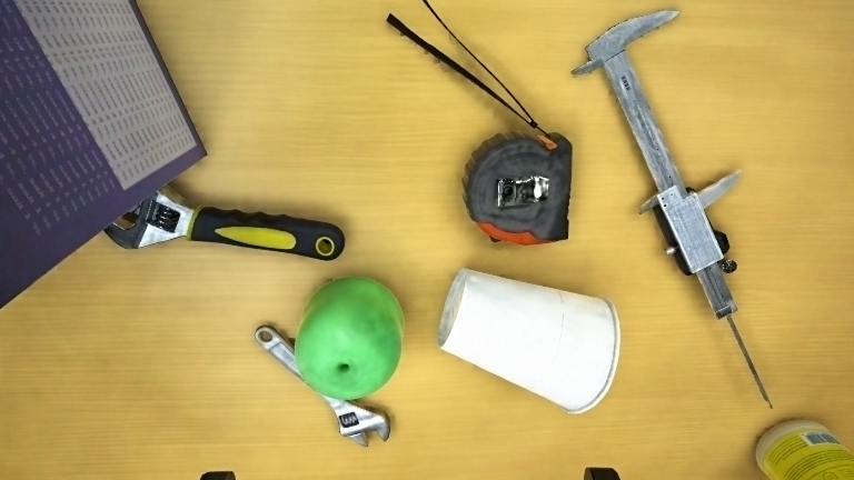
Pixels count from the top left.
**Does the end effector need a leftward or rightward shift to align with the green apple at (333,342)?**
Hmm, left.

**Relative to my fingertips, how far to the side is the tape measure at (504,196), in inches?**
I'd say 2.1 inches right.

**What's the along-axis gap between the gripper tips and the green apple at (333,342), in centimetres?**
The green apple at (333,342): 16.9 centimetres.

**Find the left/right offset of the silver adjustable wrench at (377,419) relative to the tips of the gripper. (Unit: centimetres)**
About 3.8 centimetres left.

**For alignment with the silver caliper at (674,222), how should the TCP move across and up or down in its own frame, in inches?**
Go 7.2 inches right and 0.9 inches down.

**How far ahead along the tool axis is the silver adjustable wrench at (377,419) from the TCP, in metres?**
Something like 0.225 metres.

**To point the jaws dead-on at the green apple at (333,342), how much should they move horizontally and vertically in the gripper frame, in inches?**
It's 2.3 inches left and 3.3 inches down.

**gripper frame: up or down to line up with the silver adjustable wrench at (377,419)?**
It's down in the gripper's frame.

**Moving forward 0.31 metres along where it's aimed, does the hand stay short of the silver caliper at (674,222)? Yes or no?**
no

